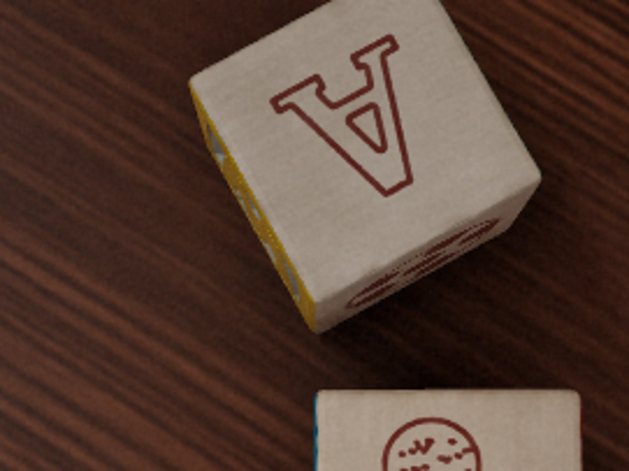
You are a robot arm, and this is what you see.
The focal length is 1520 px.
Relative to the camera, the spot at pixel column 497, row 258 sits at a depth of 7.9 inches.
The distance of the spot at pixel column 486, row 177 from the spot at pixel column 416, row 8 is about 0.8 inches.
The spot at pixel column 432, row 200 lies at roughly 6.7 inches from the camera.
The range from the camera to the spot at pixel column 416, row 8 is 6.9 inches.
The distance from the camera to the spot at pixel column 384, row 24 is 6.9 inches.
